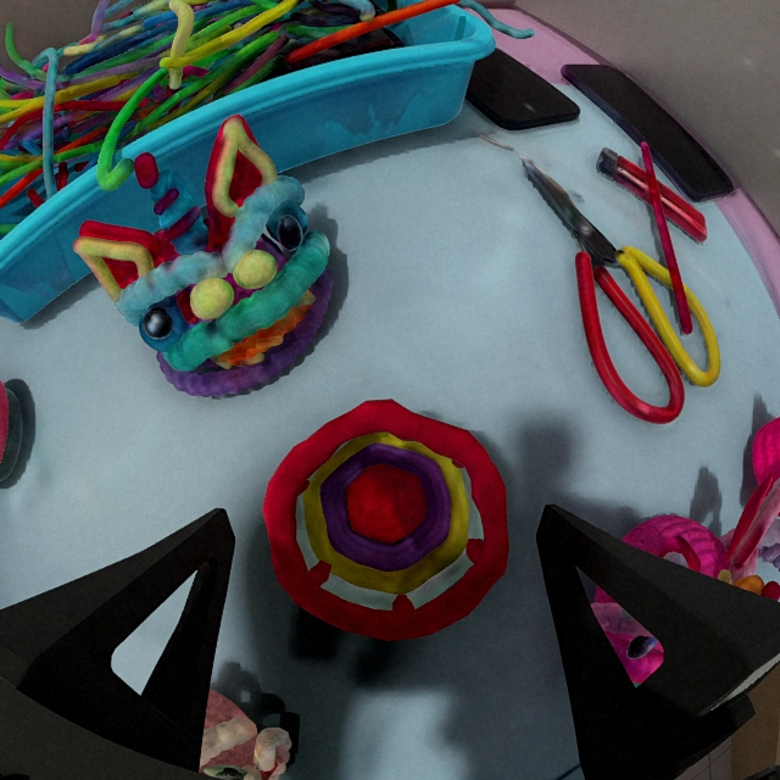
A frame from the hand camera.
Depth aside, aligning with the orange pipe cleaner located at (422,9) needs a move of 2 centimetres right and 22 centimetres up.
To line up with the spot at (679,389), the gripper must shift right.
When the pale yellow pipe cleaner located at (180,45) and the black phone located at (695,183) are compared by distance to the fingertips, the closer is the pale yellow pipe cleaner.
